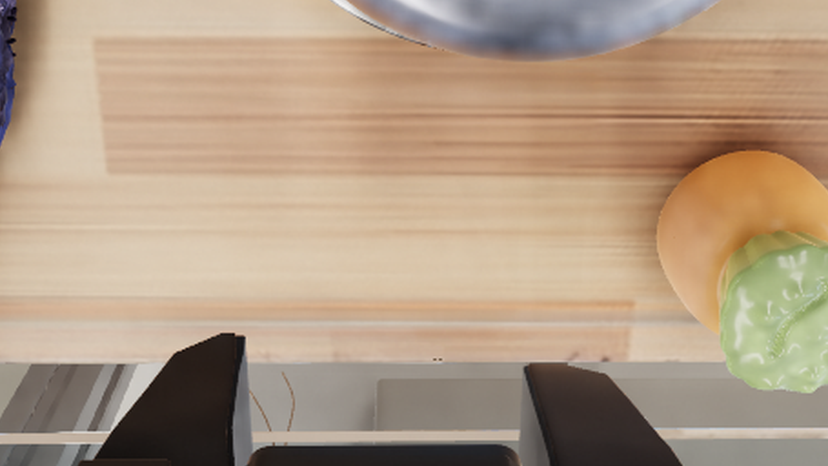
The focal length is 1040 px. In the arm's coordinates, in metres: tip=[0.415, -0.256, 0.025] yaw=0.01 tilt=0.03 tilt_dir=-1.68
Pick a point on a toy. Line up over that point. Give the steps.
Toy: at (756, 248)
Going straight down, the gripper lands at: (389, 237)
Offset right in the picture ≈ 0.069 m
Offset up in the picture ≈ 0.015 m
Picture right, in the arm's axes = (cos(yaw), sin(yaw)) = (cos(0.01), sin(0.01)) = (1.000, 0.010)
Picture up, in the arm's axes = (-sin(yaw), cos(yaw)) = (-0.010, 1.000)
Move = offset right × picture right + offset up × picture up = 0.069 × (1.000, 0.010) + 0.015 × (-0.010, 1.000) = (0.069, 0.016) m
Goal = tip + move = (0.415, -0.256) + (0.069, 0.016) = (0.484, -0.240) m
Length of the move = √(0.069² + 0.016²) = 0.071 m
Lined up already (within 0.02 m)? 0.071 ≥ 0.02, so no
